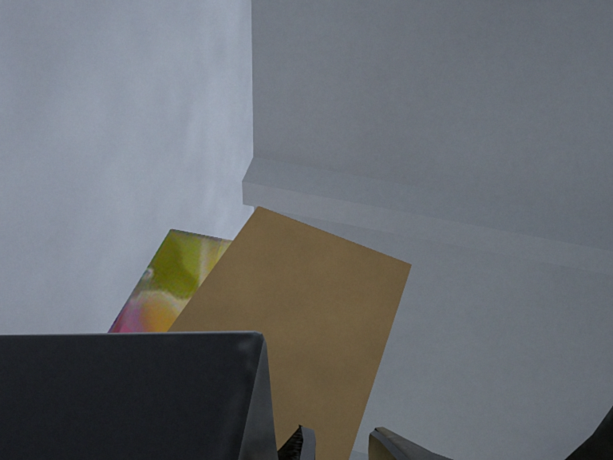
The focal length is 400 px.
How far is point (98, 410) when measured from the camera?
0.062 ft

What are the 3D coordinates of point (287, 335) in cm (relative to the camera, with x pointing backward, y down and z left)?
(-15.8, 4.2, 0.7)

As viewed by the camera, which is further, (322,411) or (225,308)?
(225,308)

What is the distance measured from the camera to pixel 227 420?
18mm

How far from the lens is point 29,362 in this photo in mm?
22

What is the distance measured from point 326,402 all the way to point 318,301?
0.133ft

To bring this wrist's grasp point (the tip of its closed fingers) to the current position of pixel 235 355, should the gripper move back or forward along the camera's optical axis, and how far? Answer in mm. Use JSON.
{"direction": "back", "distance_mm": 98}

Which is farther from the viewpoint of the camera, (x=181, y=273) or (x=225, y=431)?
(x=181, y=273)

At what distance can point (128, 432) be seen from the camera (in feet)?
0.058

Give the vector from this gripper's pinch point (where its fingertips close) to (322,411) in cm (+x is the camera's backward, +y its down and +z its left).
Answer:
(-2.0, 0.6, 0.4)

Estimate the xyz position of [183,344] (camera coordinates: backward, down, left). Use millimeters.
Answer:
(-23, 7, 7)

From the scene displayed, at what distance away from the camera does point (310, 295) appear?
17.0 centimetres

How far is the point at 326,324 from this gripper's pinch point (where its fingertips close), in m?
0.046

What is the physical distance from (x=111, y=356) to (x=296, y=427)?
0.427ft

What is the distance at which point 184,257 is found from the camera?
21.6 cm

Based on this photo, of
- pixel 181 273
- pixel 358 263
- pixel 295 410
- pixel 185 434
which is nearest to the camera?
pixel 185 434

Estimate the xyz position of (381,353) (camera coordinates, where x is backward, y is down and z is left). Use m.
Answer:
(-0.156, 0.048, -0.030)

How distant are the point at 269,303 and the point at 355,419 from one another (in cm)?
5.5

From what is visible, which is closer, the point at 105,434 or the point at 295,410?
the point at 105,434

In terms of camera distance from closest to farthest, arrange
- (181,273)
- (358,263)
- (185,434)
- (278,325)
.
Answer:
(185,434)
(278,325)
(358,263)
(181,273)

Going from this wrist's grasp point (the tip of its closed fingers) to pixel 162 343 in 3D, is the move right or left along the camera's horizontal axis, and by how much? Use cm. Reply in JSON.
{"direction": "left", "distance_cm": 1.8}

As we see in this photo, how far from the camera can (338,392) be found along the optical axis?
14.6cm

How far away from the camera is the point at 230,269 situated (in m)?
0.176

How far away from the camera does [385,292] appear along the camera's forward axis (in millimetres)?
174

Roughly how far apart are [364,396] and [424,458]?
2.61 inches

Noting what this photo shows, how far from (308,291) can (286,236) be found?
31 millimetres

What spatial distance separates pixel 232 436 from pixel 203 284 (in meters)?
0.158
